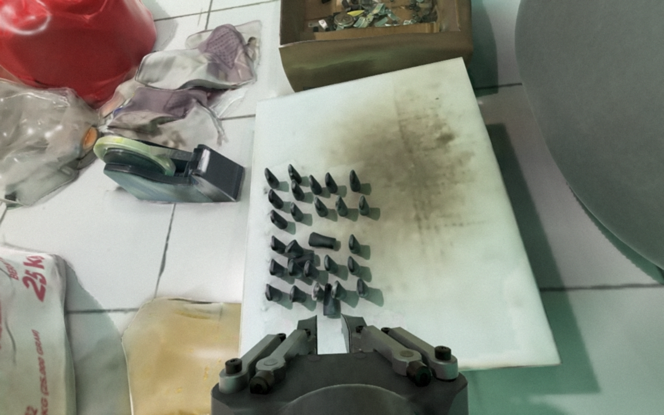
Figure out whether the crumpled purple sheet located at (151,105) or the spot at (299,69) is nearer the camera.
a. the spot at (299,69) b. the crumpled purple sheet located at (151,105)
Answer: a
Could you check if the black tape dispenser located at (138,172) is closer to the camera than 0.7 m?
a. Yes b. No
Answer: a
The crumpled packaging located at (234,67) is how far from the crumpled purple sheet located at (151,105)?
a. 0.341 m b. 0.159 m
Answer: b
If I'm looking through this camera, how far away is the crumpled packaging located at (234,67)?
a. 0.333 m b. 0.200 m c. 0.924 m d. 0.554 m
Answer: d
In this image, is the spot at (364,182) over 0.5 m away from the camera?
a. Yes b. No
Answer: b
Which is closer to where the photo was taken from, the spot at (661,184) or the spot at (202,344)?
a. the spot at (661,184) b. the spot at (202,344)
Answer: a
